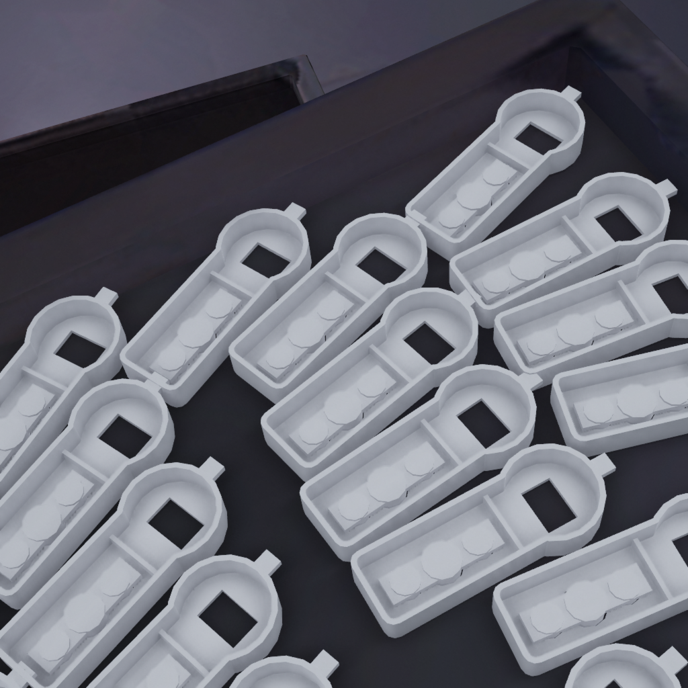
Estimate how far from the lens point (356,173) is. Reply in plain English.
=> I'd say 30 cm.
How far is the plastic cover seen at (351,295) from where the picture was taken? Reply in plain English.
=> Maybe 28 cm.
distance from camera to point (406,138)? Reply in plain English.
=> Somewhere near 30 cm.
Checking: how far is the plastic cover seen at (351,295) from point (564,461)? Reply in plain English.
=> ~6 cm
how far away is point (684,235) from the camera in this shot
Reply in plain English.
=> About 29 cm.
